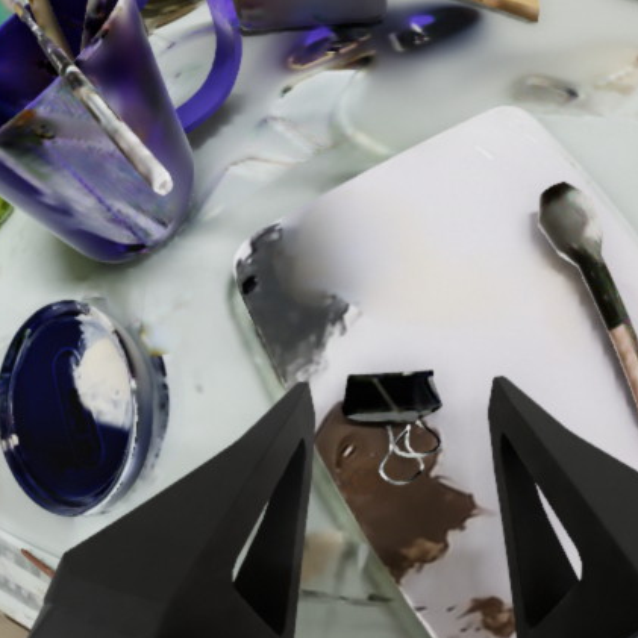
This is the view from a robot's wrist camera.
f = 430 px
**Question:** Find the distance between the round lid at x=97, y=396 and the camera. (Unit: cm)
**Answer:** 15.8

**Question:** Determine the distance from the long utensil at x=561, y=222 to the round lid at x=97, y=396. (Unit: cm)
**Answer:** 18.3

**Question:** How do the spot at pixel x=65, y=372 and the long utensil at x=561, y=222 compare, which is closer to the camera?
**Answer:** long utensil at x=561, y=222

